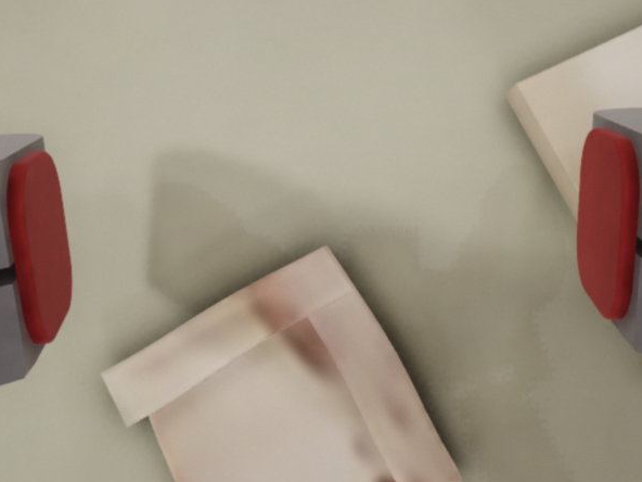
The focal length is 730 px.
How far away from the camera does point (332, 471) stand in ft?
0.620

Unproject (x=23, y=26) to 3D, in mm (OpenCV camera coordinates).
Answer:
(-84, -60, 206)

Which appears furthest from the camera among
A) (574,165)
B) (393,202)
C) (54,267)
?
(393,202)

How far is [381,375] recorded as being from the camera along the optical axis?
184mm

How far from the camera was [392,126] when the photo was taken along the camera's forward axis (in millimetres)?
197

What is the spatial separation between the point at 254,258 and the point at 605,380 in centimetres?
9.9

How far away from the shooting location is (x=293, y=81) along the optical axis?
19.9cm

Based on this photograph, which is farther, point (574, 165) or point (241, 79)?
point (241, 79)

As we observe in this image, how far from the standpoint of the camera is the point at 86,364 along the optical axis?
0.203 metres

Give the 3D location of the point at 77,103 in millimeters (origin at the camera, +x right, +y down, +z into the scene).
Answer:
(-68, -38, 204)

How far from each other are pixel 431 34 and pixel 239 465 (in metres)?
0.126

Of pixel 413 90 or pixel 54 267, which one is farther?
pixel 413 90

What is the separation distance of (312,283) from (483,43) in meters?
0.079

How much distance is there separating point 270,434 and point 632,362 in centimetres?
9.7

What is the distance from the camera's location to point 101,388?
0.665 ft

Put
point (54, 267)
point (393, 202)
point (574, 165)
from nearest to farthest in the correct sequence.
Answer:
point (54, 267)
point (574, 165)
point (393, 202)

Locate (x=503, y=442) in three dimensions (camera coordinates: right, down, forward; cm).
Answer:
(4.9, 5.4, 19.4)

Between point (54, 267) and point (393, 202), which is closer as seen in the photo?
point (54, 267)

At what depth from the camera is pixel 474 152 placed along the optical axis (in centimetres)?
19.5

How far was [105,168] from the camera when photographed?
0.203m

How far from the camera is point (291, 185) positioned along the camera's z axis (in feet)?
0.653

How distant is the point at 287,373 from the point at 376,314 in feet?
0.094

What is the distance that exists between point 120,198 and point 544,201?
0.380ft
